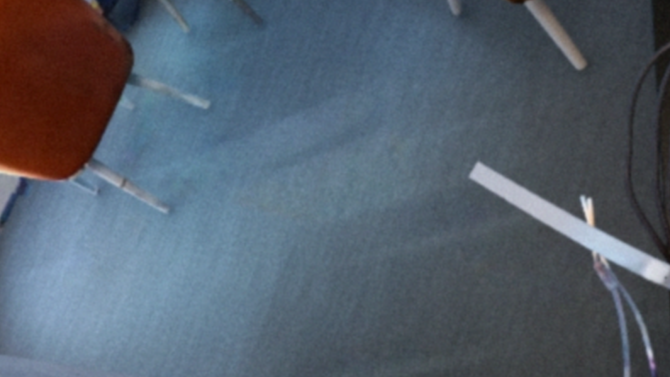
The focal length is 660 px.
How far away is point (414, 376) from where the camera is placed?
1522 mm

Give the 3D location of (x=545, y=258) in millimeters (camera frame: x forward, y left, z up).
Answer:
(1431, -469, -157)

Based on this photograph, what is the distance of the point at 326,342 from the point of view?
170.4 cm

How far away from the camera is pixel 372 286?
168.2 centimetres

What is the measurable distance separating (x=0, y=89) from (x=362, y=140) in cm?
91.5

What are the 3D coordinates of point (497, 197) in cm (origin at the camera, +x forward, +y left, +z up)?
(155.6, -39.2, -2.3)

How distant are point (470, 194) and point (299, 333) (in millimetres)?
588

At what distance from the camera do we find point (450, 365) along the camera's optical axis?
147.7 cm

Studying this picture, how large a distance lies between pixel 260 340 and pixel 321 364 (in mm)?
227

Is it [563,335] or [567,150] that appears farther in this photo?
[567,150]

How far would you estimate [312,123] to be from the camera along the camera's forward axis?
202.2 cm

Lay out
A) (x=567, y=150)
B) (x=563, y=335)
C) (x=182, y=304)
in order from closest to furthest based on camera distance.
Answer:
(x=563, y=335) < (x=567, y=150) < (x=182, y=304)

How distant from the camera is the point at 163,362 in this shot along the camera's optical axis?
2030 millimetres

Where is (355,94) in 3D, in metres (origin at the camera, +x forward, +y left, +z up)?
(1.961, -0.062, 0.279)

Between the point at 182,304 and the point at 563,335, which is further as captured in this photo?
the point at 182,304

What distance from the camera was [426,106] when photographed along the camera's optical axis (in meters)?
1.786

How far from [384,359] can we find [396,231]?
0.322m

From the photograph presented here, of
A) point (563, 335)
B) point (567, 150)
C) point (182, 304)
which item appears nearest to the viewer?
point (563, 335)

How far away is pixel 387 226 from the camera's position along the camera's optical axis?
172.0 cm

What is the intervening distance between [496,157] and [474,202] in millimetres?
127

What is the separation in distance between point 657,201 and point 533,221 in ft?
3.278

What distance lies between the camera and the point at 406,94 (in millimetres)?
1844
